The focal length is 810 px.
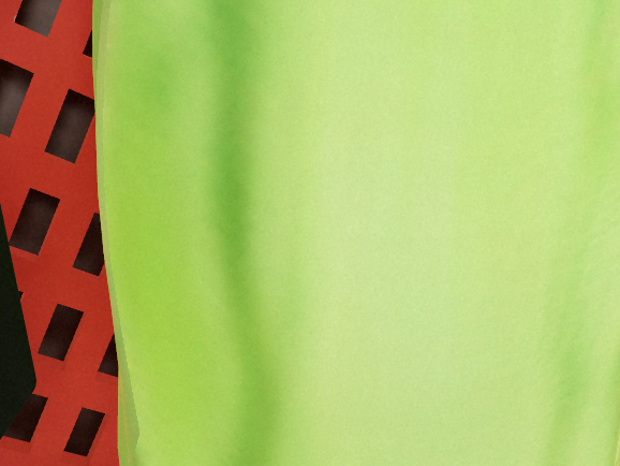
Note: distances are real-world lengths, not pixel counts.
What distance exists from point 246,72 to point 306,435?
0.025m

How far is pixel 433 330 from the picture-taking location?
0.056 meters

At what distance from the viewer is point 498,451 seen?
0.059m

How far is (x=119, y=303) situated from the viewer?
66 mm

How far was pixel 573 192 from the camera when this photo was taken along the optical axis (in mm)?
58

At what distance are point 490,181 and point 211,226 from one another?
0.064ft

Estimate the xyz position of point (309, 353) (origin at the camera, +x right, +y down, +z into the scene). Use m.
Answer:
(0.000, 0.008, 0.056)

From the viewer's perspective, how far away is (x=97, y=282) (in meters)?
0.097

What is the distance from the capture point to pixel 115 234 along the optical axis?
63 mm

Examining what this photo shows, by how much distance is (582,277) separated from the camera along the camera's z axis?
6.0cm

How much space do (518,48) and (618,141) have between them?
1.2 cm

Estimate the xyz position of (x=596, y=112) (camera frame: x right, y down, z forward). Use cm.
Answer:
(2.0, -0.9, 5.8)

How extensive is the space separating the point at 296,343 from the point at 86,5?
5.1 cm

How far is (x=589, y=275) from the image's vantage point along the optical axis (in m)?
0.060

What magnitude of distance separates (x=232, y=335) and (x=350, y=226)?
1.2 centimetres

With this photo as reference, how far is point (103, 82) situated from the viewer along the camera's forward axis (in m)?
0.062

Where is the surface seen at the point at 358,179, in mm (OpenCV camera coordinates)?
(3, -3, 54)

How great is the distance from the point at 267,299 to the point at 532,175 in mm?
20
